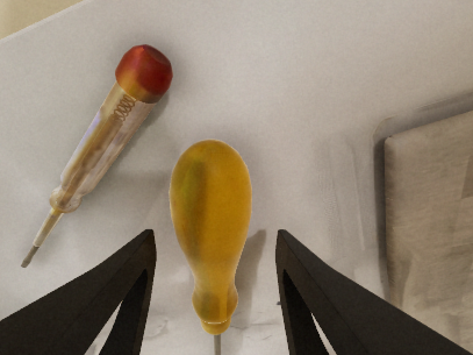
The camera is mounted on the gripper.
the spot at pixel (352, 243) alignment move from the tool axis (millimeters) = right: 63, down: 16
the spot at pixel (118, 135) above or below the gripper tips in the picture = above
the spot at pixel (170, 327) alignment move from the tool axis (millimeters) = left: 30, down: 96
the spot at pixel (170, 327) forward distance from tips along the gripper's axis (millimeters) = 29
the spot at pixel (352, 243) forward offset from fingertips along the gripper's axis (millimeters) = 17
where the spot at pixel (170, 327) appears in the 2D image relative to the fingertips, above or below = below
